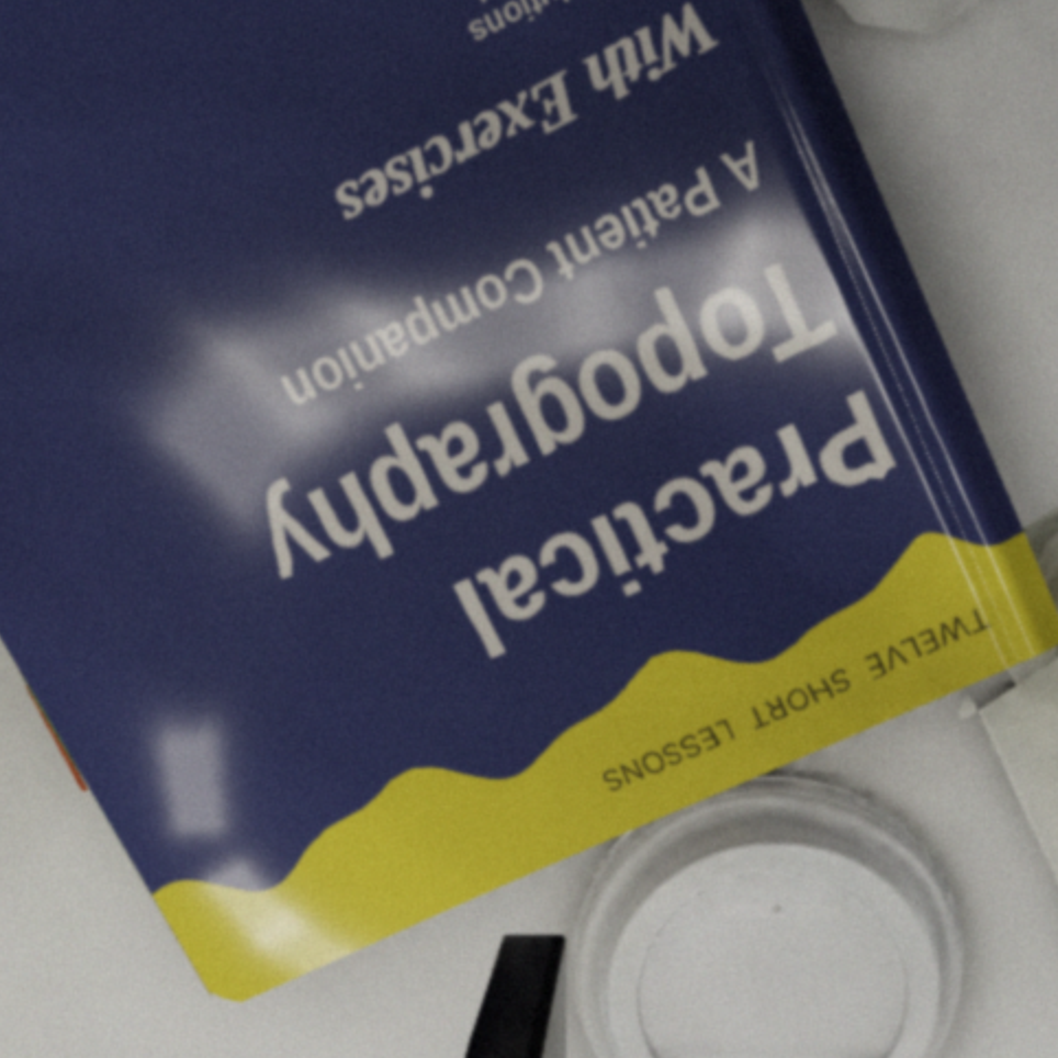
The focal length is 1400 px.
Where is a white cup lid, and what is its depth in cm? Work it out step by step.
Location: (819, 909)
Endpoints: (590, 1043), (950, 890)
Apparent size = √((950 - 590)² + (1043 - 890)²) = 391 px
Physical size ≈ 9.0 cm
Distance from the camera = focal length · physical size / apparent size = 1400 · 9.0 / 391 = 32.2 cm
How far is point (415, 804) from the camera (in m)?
0.274
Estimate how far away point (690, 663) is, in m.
0.266
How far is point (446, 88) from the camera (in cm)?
24.2
